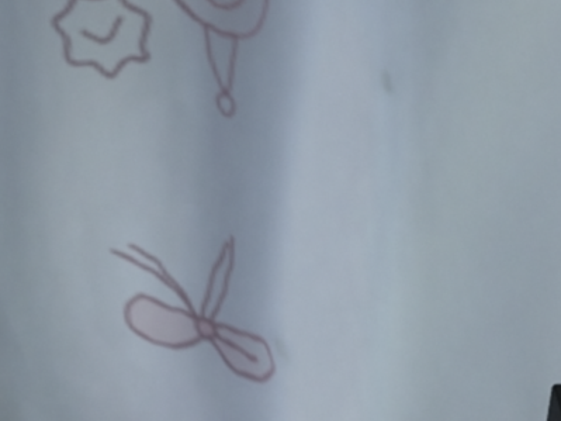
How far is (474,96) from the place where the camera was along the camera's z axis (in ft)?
0.697

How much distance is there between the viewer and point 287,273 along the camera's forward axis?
0.249 meters

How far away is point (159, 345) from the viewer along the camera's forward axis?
0.908ft

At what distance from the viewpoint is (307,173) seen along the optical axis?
237 millimetres

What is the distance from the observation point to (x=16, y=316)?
0.291 m

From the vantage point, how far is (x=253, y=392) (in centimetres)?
26.6

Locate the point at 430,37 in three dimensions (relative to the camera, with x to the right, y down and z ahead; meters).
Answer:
(0.019, -0.021, 0.209)

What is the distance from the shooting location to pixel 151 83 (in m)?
0.248

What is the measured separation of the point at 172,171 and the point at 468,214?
53mm

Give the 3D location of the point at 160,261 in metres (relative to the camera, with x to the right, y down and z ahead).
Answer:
(-0.019, 0.008, 0.267)

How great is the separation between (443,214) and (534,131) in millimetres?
17

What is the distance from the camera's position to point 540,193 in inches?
8.70

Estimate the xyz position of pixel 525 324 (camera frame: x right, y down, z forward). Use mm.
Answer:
(33, 16, 232)

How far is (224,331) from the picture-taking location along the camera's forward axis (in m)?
0.267
